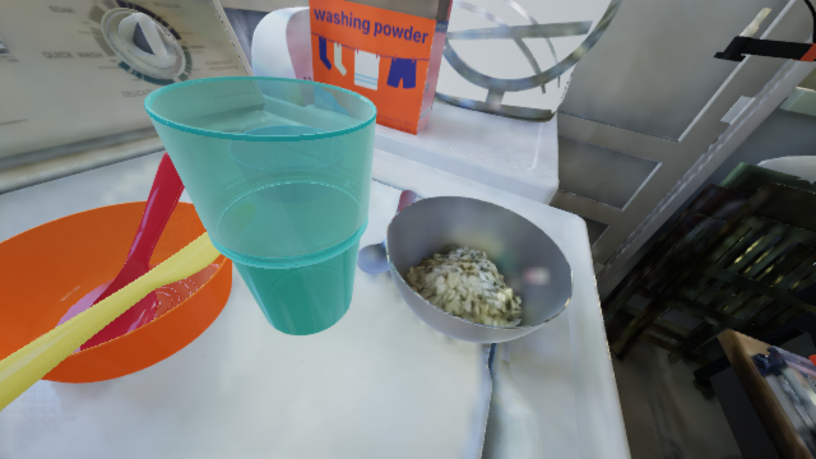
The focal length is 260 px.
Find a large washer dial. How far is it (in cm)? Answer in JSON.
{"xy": [147, 36], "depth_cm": 31.0}
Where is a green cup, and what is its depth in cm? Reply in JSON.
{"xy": [311, 176], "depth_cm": 9.6}
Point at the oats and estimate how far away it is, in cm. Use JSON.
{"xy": [506, 316], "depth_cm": 18.1}
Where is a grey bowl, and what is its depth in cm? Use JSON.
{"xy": [533, 259], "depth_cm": 20.2}
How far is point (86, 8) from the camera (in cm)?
28.4
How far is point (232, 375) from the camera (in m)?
0.154
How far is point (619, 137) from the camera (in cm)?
104.2
